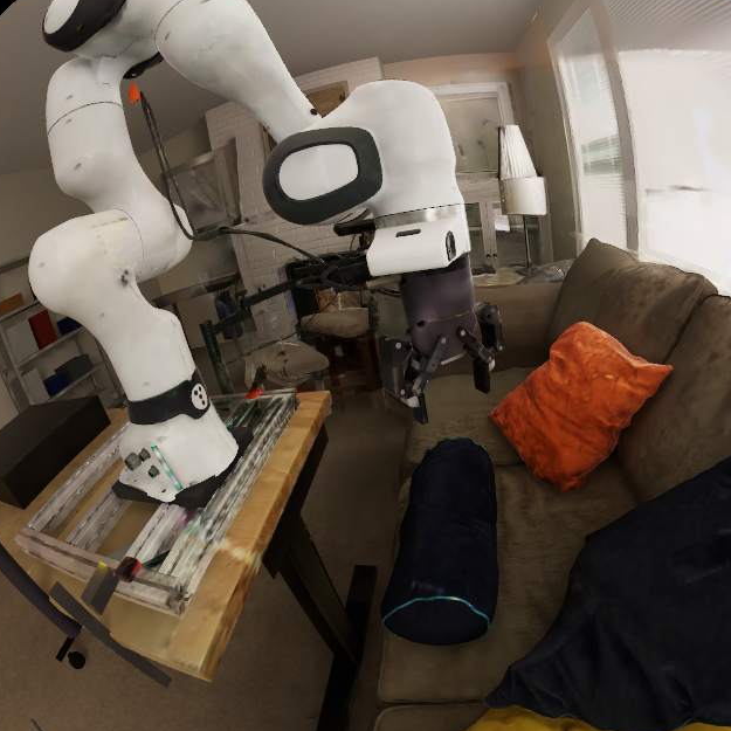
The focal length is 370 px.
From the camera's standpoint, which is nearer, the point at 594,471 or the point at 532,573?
the point at 532,573

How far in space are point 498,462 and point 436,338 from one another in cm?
64.1

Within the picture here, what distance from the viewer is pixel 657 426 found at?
1.919 feet

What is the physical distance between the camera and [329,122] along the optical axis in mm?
280

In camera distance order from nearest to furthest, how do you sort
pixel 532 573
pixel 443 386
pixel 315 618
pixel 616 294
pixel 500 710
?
pixel 500 710 → pixel 532 573 → pixel 315 618 → pixel 616 294 → pixel 443 386

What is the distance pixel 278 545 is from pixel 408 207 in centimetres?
48.2

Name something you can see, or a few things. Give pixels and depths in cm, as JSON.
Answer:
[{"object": "dark blue square pillow", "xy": [643, 653], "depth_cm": 20.7}, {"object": "dark blue cylindrical bolster pillow", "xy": [449, 483], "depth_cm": 62.7}, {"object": "orange pillow", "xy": [569, 425], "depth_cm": 71.0}]

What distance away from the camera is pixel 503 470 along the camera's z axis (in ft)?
2.76

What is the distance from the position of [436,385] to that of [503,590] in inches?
33.12

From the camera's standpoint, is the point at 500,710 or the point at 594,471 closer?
the point at 500,710

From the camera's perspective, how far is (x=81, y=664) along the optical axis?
2.471ft

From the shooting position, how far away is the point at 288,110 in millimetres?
360

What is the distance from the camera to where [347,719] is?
1.960ft

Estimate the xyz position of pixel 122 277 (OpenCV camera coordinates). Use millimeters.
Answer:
(-276, -106, 352)

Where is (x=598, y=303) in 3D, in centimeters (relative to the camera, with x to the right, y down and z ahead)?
(67.4, -19.5, 92.3)

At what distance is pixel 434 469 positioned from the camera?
673 millimetres

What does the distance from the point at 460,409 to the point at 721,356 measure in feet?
2.51

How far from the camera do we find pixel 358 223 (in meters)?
1.05
